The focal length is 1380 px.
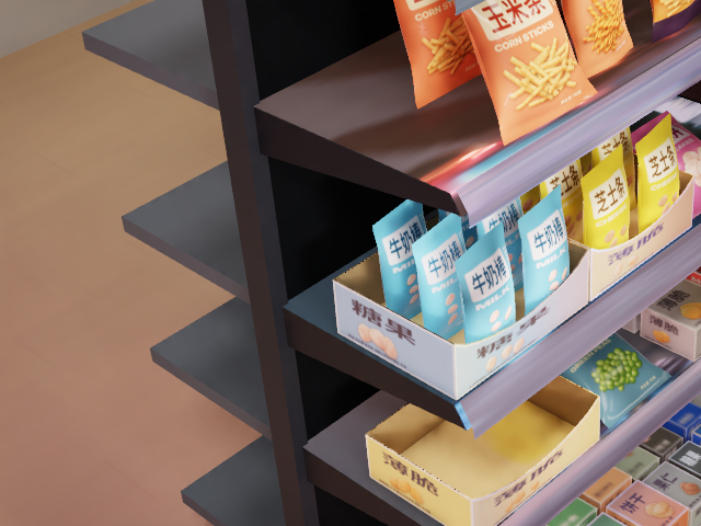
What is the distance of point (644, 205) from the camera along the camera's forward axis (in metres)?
2.042

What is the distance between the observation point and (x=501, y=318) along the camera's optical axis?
1.864 meters

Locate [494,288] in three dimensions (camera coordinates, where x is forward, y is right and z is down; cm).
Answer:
(183.4, 19.1, 3.4)

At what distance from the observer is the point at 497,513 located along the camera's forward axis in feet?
6.649

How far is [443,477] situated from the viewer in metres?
2.128

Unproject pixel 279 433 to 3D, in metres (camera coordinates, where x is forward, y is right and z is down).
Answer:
(2.212, -0.113, 0.273)

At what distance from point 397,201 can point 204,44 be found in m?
0.387

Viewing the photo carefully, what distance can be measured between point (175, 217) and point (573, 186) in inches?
26.49

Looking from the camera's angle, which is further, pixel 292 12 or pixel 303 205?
pixel 303 205

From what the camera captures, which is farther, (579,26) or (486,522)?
(486,522)

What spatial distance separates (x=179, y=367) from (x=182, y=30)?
2.054 feet

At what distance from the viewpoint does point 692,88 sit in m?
2.502

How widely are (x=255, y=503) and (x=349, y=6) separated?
107.9 cm

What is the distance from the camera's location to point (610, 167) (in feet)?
6.467

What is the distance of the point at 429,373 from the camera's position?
1.865m

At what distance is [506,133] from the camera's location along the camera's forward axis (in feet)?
5.643

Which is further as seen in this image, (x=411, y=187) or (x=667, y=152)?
(x=667, y=152)
